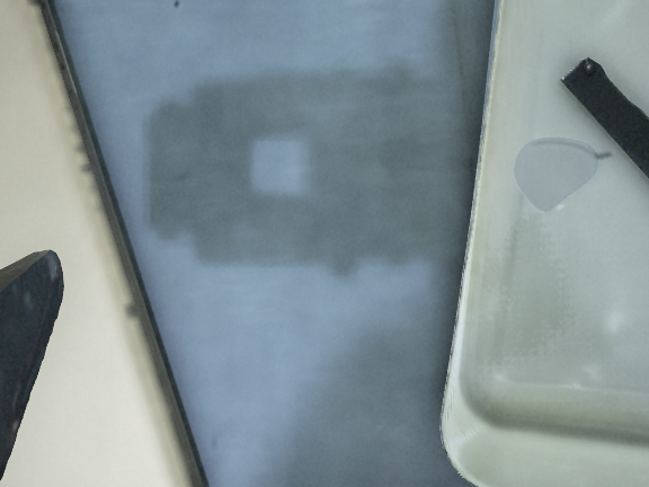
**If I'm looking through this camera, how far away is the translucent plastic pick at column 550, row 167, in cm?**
19.1 cm.

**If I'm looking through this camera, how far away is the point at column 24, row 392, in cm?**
11.2 cm.

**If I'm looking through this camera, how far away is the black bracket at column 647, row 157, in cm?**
19.0 cm.

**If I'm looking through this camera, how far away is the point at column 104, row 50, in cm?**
19.8 cm.

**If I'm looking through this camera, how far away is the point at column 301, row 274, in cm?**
20.0 cm.

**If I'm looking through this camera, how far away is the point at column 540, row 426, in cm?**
19.3 cm.

